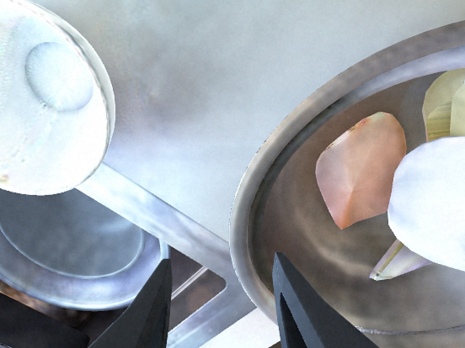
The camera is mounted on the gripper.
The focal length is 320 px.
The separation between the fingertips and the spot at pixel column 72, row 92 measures 20 cm.
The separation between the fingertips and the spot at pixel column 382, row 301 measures 22 cm.
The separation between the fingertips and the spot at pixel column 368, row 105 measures 18 cm.
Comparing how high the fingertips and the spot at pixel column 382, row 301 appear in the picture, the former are higher.
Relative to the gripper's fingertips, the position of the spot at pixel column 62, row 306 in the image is lower.
